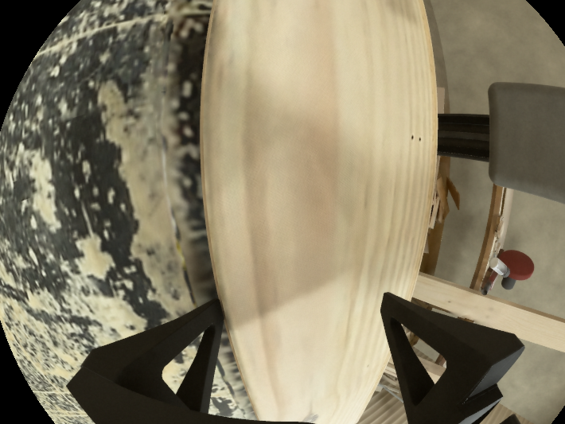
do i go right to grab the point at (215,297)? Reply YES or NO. NO
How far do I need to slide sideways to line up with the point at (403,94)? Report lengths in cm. right: 7.4 centimetres
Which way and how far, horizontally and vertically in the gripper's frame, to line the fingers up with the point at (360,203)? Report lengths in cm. right: 3.6 centimetres, up: 4.9 centimetres
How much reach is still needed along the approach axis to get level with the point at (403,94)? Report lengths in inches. about 2.3 inches
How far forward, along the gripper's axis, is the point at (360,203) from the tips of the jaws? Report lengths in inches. about 1.3 inches
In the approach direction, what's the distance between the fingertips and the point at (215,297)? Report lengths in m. about 0.006 metres
